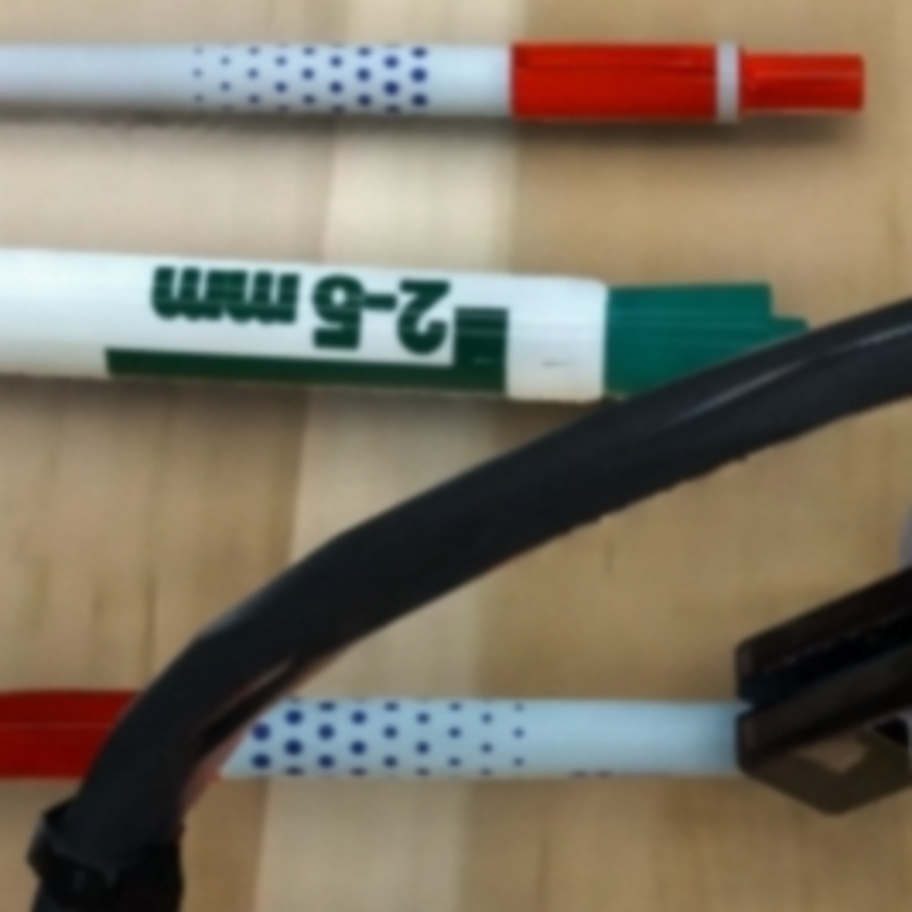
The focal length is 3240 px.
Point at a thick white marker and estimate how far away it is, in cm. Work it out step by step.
Pixel: (138, 302)
Opposite edges: (272, 385), (278, 263)
Apparent span = sqrt((278 - 272)^2 + (385 - 263)^2) = 122 px
Actual span: about 1.7 cm
Depth = focal length * actual span / apparent span = 3240 * 1.7 / 122 = 45.1 cm
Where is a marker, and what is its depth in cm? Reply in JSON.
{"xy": [131, 76], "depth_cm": 47.1}
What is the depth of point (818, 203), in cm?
48.3
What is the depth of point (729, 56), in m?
0.48
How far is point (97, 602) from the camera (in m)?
0.44
